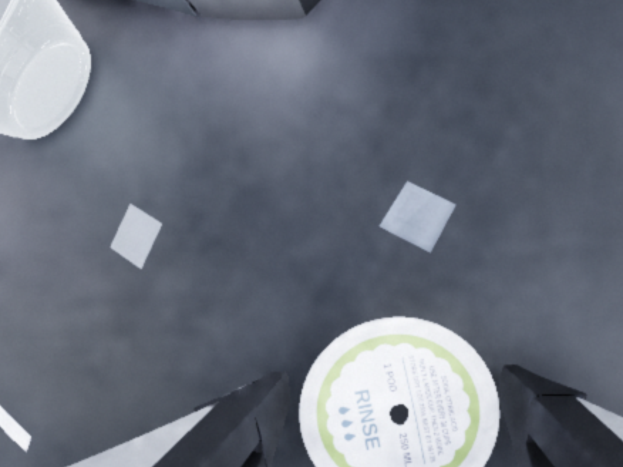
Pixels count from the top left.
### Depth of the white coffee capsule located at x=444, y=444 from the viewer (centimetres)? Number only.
11.6

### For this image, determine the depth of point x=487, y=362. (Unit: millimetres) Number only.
157

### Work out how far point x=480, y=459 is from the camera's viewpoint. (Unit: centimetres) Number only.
11.2

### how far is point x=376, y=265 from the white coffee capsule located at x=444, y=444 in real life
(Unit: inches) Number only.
2.8

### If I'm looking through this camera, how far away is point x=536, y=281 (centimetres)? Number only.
15.8

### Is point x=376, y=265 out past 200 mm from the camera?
nope

